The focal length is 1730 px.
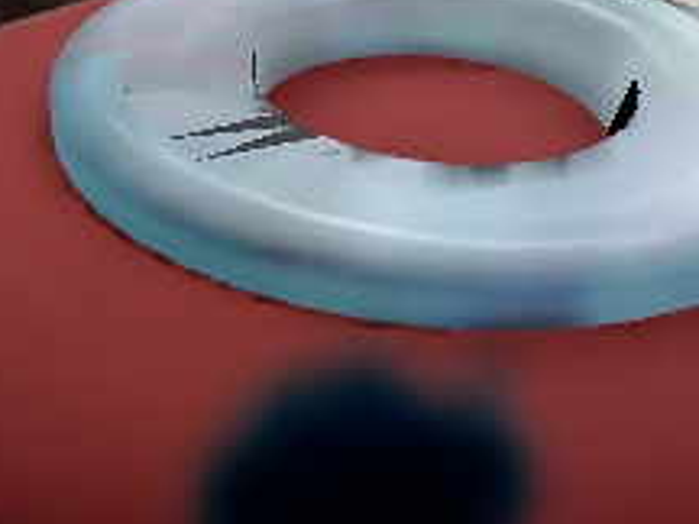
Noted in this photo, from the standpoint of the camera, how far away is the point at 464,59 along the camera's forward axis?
7.5 centimetres

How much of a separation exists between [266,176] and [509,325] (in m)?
0.010

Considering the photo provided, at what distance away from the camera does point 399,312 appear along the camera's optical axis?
0.061 meters

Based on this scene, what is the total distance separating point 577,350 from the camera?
0.062 meters

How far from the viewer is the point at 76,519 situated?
61mm

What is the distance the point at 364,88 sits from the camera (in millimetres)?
73

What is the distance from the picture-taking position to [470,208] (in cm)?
6.3

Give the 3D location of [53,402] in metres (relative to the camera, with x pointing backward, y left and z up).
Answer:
(-0.062, 0.011, -0.005)

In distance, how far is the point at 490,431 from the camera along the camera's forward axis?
6.1cm

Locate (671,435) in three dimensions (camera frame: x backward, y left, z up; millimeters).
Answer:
(-62, -11, -6)

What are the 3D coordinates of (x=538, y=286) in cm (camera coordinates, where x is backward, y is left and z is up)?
(-6.1, -0.7, -0.1)

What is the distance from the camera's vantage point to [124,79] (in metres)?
0.067

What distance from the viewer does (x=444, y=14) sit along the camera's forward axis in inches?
2.92

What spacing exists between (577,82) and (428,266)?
0.053 ft

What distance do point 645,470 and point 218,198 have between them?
1.8cm
